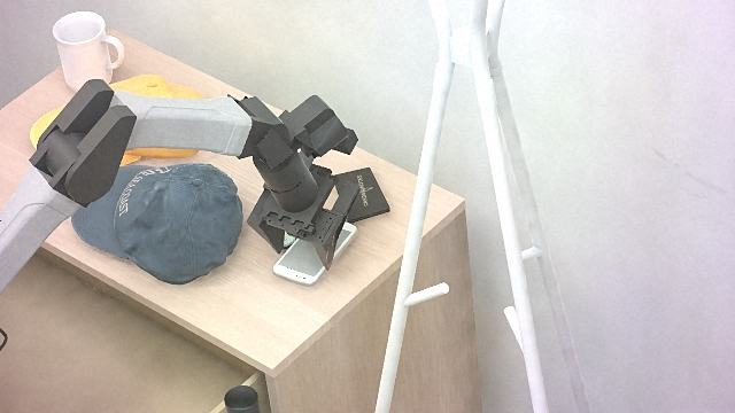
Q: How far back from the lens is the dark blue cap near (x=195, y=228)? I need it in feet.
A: Depth: 10.5 ft.
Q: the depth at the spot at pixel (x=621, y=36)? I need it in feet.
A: About 9.8 ft from the camera.
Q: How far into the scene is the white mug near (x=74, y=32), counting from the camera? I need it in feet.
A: Around 11.6 ft.
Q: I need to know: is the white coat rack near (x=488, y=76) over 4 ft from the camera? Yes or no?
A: Yes
